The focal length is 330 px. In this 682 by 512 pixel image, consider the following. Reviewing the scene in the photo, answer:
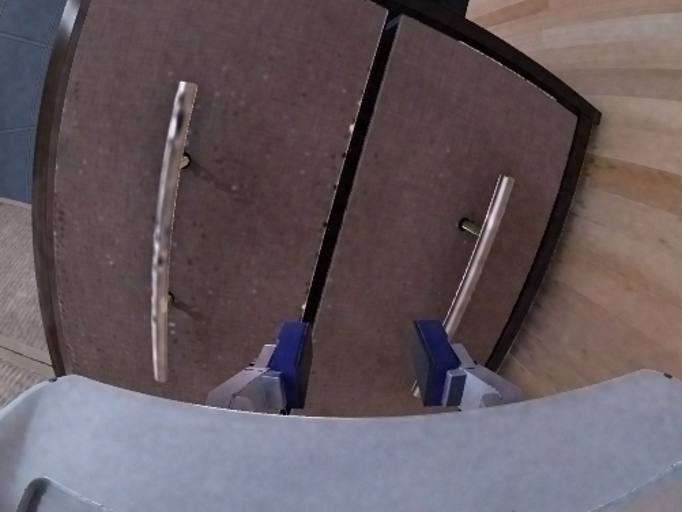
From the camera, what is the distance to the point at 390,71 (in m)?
0.192

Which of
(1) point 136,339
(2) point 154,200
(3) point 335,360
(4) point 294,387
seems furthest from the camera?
(3) point 335,360

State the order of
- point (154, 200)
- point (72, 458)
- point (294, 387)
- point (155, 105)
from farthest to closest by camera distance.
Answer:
point (154, 200), point (155, 105), point (294, 387), point (72, 458)

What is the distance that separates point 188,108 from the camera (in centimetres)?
14.5

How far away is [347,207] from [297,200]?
0.035 meters

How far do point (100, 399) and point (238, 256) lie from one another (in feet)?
0.507

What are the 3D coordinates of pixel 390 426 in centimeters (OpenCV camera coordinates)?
(1.1, 3.9, 6.9)

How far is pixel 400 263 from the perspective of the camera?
249 mm

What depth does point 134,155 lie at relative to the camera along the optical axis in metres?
0.175

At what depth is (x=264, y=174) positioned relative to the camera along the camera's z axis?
201mm

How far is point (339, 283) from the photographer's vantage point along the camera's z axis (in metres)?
0.243

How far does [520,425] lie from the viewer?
6.3cm

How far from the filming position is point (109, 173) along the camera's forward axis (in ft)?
0.572

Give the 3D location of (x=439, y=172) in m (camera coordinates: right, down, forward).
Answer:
(0.071, -0.060, 0.228)

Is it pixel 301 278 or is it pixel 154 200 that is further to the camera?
pixel 301 278

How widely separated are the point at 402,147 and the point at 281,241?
0.104 metres

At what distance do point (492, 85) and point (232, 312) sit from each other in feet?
0.853

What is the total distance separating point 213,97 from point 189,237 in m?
0.091

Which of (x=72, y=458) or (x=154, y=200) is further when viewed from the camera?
(x=154, y=200)

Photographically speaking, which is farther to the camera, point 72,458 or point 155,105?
point 155,105

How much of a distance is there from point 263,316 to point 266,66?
0.172m

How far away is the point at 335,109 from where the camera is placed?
0.639 ft

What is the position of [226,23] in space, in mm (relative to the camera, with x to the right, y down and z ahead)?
(-71, -139, 158)
